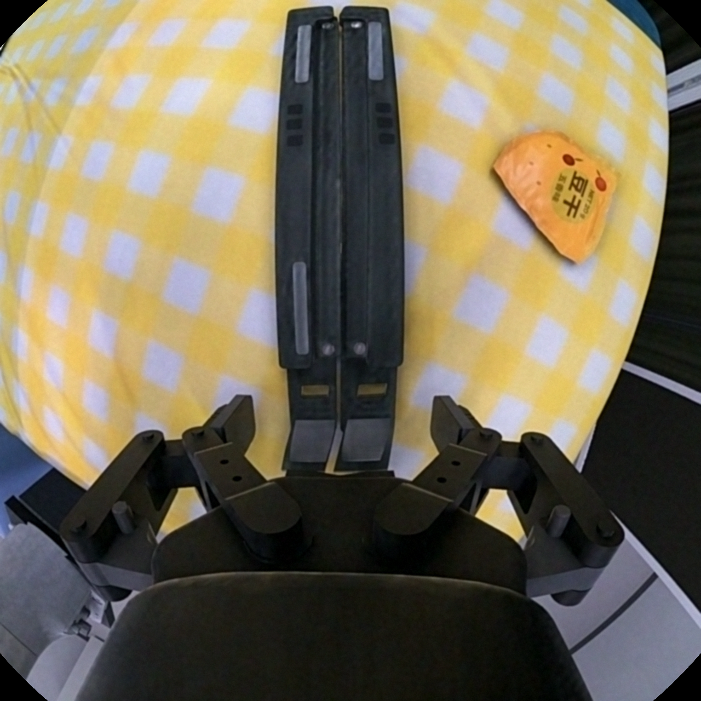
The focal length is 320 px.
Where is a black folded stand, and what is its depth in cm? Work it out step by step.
Location: (332, 294)
Opposite edges: (274, 239), (404, 239)
Size in the image = 404 - 274 = 130 px
True size ≈ 6.2 cm
Distance from the camera = focal length * true size / size in the image = 320 * 6.2 / 130 = 15.3 cm
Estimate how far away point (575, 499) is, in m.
0.063
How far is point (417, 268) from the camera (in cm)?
16.5
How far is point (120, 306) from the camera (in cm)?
16.8
